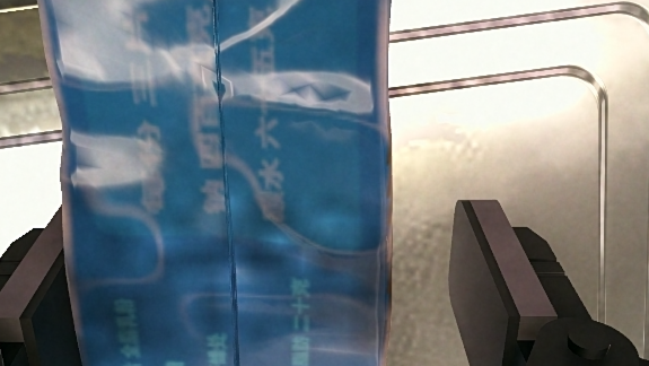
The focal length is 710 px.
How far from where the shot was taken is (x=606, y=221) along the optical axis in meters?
0.172

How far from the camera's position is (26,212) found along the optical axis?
0.551ft

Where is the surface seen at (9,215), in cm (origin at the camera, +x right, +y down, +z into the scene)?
(-7.5, 0.8, 16.8)

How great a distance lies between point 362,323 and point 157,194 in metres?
0.039

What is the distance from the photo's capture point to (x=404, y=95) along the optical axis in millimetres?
159

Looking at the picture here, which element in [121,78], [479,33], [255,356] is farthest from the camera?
[479,33]

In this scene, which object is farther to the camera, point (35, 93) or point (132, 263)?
point (35, 93)

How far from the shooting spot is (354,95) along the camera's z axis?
9.5 centimetres

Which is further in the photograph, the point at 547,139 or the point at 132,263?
the point at 547,139

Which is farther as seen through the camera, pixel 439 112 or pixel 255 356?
pixel 439 112

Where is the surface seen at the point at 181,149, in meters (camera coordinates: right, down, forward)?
(-0.020, -0.005, 0.099)

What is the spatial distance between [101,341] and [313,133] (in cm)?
4.9

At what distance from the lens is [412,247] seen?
0.173 metres

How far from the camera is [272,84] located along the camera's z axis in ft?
0.310

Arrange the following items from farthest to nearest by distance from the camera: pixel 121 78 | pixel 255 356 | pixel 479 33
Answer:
pixel 479 33
pixel 255 356
pixel 121 78

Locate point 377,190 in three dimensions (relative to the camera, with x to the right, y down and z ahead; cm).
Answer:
(0.8, 0.1, 10.2)

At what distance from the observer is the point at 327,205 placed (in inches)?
4.11

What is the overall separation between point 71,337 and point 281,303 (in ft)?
0.109

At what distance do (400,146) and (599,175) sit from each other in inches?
1.87

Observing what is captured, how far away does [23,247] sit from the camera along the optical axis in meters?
0.119

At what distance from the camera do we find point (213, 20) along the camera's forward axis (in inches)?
3.55

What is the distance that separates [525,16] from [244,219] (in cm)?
8.6
